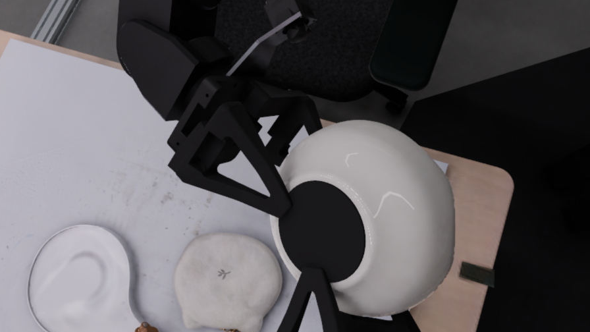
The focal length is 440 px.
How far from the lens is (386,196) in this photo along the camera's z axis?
26.2 cm

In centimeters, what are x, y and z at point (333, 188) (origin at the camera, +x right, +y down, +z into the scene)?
(2.3, 1.4, 26.9)

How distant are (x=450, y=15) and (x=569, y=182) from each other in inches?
19.06

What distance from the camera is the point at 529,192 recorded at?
96.6 centimetres

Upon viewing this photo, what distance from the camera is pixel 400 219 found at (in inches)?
10.24

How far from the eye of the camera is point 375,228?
10.18 inches

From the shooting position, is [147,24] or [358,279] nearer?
[358,279]

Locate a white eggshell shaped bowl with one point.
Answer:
(366, 199)

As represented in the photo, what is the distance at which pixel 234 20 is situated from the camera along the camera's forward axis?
37.23 inches

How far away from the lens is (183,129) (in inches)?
12.38

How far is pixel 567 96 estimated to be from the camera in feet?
3.275

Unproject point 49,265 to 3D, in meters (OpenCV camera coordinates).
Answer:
(-0.374, 0.151, 0.662)

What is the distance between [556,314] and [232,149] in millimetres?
863

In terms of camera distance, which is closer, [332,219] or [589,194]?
[332,219]

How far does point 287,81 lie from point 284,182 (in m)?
0.645

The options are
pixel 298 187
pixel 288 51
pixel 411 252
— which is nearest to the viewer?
pixel 411 252

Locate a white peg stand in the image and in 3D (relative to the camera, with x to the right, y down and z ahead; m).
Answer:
(70, 301), at (-0.332, 0.201, 0.645)

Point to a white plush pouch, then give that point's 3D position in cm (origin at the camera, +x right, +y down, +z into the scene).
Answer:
(207,267), at (-12.1, 14.0, 60.7)

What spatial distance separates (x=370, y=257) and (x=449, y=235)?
2.14 inches

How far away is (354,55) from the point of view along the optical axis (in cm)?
88.8
